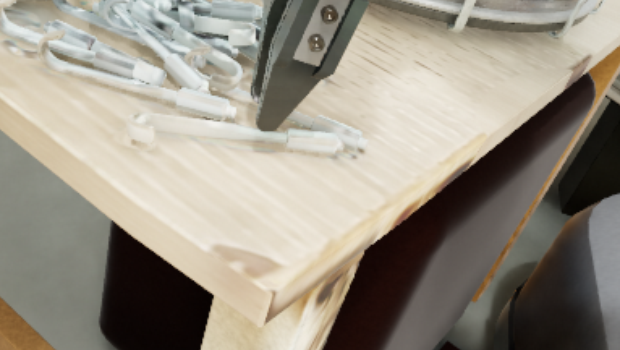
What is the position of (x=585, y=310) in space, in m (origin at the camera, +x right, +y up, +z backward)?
(0.251, -0.124, -0.621)

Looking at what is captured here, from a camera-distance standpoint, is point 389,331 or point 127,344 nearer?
point 389,331

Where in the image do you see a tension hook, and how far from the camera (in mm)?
(301, 140), 262 mm

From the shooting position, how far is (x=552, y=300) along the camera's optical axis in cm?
68.7

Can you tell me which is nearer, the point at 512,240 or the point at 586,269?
the point at 586,269

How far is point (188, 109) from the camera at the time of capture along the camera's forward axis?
266 millimetres

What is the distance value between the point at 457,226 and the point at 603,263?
0.881 feet

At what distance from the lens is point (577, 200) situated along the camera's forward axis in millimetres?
1157

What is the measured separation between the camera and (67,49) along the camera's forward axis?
0.905 feet

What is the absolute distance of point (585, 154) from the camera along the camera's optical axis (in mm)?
1167

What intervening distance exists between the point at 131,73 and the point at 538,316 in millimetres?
570

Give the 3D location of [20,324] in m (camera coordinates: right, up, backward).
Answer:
(-0.230, -0.119, -0.524)

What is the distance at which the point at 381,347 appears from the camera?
1.623 ft

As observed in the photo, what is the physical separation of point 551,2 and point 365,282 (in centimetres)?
21.3

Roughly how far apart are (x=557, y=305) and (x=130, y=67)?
538 millimetres

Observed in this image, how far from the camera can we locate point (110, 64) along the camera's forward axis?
10.66 inches

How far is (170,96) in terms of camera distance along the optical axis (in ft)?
0.874

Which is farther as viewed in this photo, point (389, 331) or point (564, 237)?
point (564, 237)
